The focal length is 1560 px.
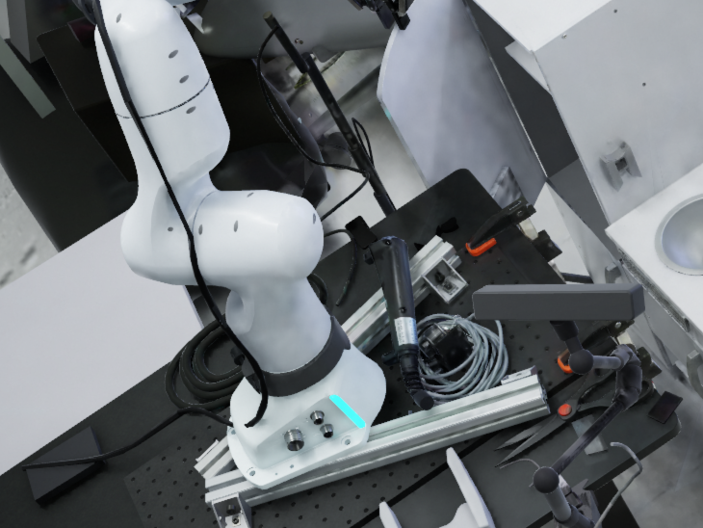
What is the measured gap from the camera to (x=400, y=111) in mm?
2296

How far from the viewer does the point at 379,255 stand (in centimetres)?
209.3

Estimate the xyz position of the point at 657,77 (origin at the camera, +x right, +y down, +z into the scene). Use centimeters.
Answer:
(45.4, -27.7, 231.2)

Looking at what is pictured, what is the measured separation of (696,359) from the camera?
2.380 m

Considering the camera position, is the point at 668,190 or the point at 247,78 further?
the point at 247,78

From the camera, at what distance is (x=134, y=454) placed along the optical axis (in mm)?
2198

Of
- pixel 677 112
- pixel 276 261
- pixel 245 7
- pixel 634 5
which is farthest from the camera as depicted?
pixel 245 7

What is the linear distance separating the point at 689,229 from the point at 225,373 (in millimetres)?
768

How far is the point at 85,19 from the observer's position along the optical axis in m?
3.474

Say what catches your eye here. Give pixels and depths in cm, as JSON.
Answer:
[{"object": "enabling switch", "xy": [394, 290], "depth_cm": 206.0}]

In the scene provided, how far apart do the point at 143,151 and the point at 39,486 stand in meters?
0.709

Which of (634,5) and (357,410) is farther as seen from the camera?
(634,5)

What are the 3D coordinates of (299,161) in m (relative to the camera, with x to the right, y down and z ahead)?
(-0.110, -0.219, 3.319)

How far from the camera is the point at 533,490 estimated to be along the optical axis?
188.0 centimetres

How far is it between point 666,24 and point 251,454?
34.56 inches

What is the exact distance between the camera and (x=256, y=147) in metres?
3.370

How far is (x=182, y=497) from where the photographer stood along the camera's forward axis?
2.091 meters

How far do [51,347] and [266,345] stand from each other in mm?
753
